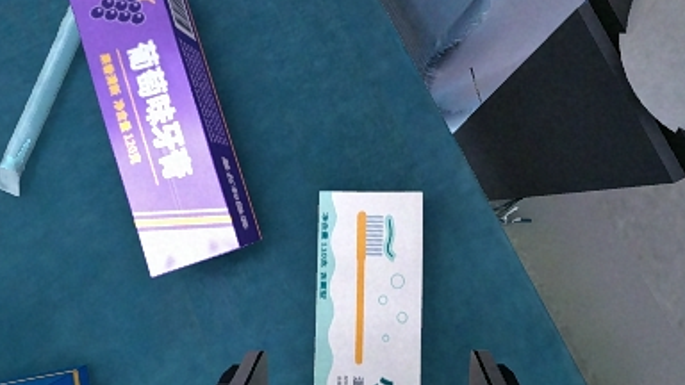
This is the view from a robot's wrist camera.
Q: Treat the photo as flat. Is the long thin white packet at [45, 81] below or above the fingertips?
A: above
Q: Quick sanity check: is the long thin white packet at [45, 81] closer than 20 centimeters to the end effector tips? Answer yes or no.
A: no
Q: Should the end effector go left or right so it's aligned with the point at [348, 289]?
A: left
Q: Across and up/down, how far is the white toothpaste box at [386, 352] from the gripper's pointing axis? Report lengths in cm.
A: 0.9 centimeters to the right, then 2.2 centimeters down
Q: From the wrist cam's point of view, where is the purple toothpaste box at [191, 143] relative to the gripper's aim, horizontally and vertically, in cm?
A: 10.5 centimeters to the left, then 8.9 centimeters up
